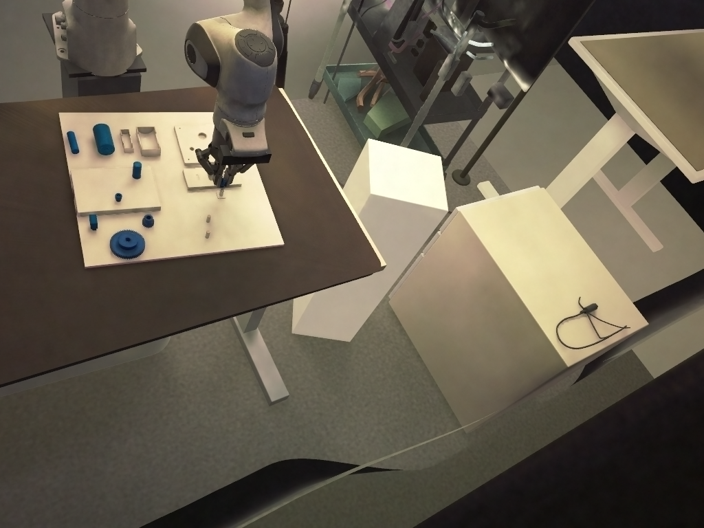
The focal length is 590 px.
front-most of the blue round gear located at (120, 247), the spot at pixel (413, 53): The blue round gear located at (120, 247).
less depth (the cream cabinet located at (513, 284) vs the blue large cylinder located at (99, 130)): The blue large cylinder.
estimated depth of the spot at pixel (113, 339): 1.01 meters.
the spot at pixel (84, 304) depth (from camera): 1.03 meters.
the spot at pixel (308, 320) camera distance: 2.02 meters.
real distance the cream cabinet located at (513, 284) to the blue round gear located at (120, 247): 1.11 meters.
